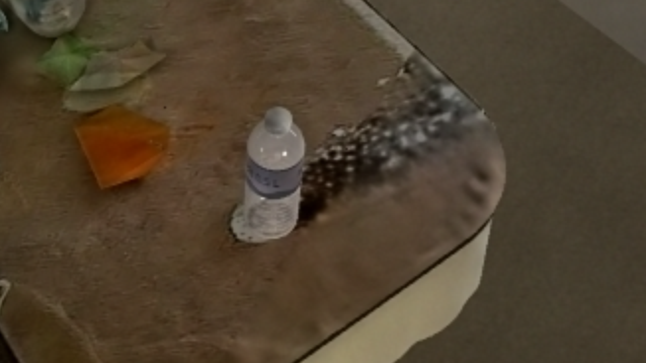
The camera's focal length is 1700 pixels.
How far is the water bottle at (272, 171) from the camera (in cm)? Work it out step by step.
True span ≈ 6.1 cm
Edges: (245, 170), (301, 174)
Apparent span = √((301 - 245)² + (174 - 170)²) = 56 px
Depth = focal length × true span / apparent span = 1700 × 6.1 / 56 = 185.2 cm
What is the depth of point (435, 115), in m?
2.02
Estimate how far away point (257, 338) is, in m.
1.87
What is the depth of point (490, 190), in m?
1.96
